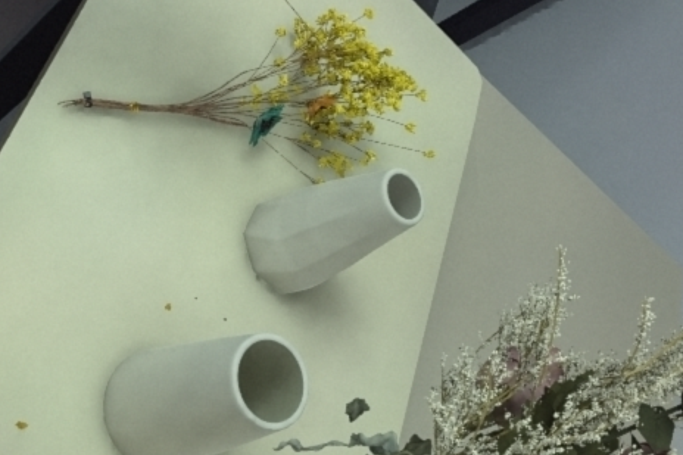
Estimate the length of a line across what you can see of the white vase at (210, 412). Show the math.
Physical span ≈ 6.9 cm
Opposite edges: (187, 343), (224, 451)
Apparent span = √((224 - 187)² + (451 - 343)²) = 114 px
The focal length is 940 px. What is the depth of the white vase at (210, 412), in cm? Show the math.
Distance from the camera = focal length · physical span / apparent span = 940 · 6.9 / 114 = 56.9 cm
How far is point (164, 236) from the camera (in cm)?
67.1
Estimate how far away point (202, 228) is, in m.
0.695
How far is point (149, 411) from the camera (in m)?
0.570
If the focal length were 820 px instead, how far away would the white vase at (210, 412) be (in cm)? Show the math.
Distance from the camera = focal length · physical span / apparent span = 820 · 6.9 / 114 = 49.6 cm
